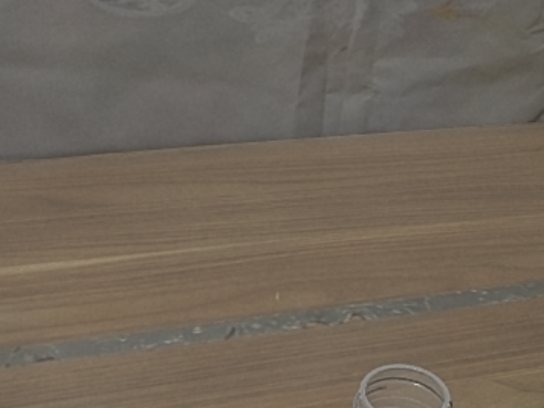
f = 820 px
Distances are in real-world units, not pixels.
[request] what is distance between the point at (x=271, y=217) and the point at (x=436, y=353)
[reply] 19.4 cm
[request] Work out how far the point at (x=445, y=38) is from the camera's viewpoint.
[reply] 74.2 cm
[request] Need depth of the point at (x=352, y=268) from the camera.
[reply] 57.8 cm
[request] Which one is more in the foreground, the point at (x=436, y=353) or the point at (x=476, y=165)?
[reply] the point at (x=436, y=353)
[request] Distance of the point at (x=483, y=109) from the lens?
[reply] 79.5 cm
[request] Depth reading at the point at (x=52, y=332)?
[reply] 51.1 cm
